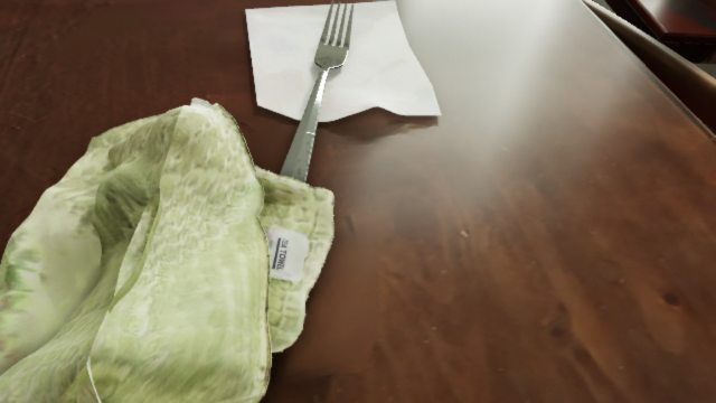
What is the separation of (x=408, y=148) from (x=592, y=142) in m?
0.148

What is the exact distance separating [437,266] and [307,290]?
0.081 meters

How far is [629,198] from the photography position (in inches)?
13.53

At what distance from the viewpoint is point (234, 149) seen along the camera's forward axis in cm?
28.7

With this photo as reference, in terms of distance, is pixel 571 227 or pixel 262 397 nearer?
pixel 262 397

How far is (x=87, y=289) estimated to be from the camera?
0.761 feet

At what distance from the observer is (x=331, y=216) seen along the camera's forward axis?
0.289 meters

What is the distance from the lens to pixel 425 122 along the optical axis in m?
0.373

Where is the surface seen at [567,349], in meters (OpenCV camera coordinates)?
(0.113, 0.080, 0.264)

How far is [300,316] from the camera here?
0.246 metres

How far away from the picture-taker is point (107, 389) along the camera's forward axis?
0.619 ft

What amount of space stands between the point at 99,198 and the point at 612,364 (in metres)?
0.278

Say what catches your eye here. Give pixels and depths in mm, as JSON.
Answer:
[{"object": "metal fork", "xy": [331, 54], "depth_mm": 409}]

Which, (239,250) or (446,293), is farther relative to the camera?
(446,293)

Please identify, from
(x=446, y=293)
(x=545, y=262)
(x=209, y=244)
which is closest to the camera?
(x=209, y=244)

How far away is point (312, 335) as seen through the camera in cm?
25.3

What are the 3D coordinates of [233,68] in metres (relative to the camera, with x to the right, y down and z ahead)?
(-0.099, -0.106, 0.390)

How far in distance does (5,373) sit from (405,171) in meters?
0.242
